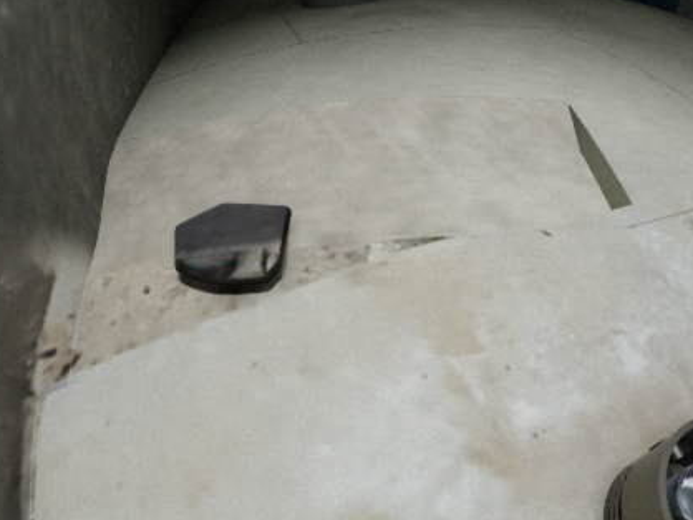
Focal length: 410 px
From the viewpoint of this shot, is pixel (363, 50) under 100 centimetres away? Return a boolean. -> true
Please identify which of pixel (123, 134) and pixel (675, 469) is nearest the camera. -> pixel (675, 469)
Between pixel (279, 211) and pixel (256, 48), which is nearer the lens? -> pixel (279, 211)
